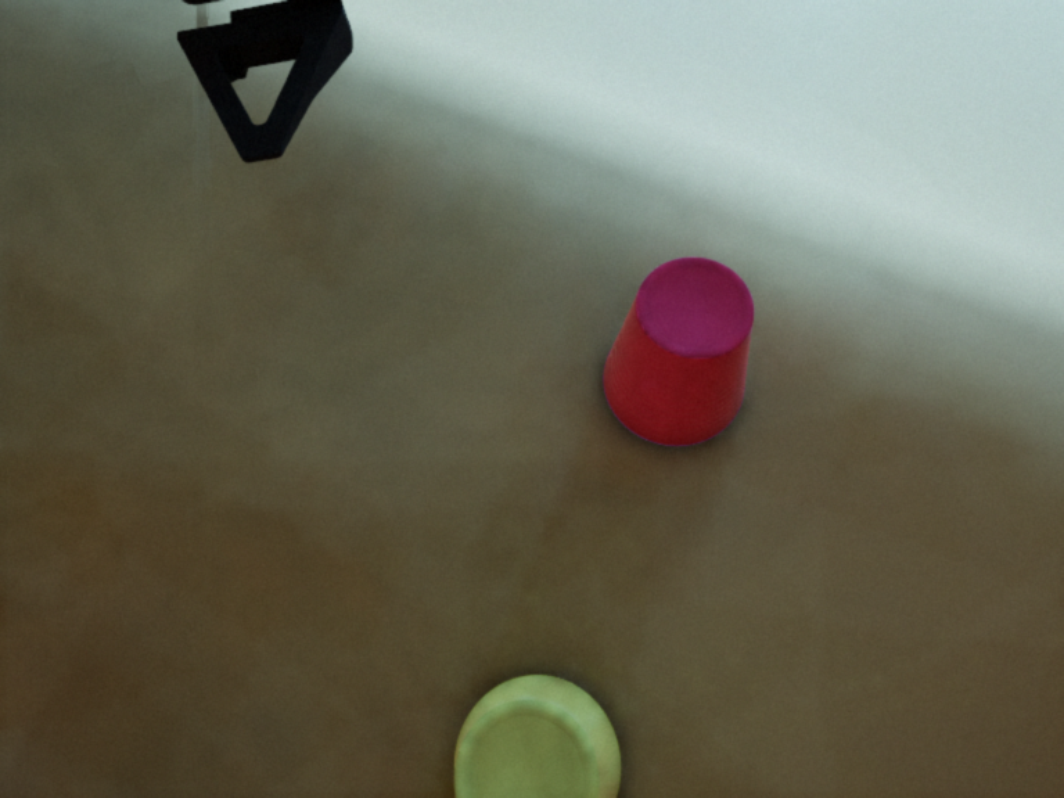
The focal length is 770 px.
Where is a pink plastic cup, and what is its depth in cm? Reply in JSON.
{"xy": [698, 394], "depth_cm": 35.9}
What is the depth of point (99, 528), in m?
0.407
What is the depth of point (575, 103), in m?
0.496
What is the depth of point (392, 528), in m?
0.398
